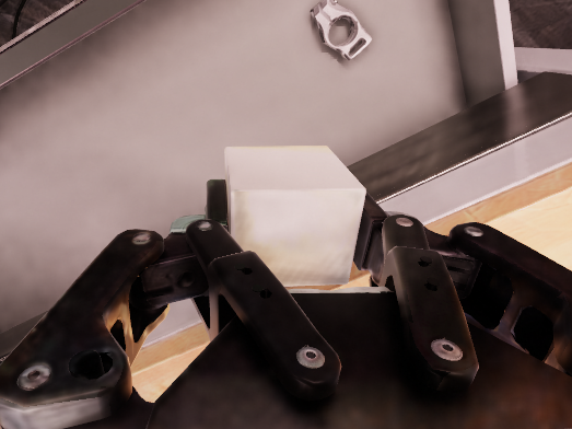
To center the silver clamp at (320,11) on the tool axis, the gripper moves 0.067 m to the right and 0.069 m up.
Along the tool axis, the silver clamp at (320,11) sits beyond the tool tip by 0.212 m.
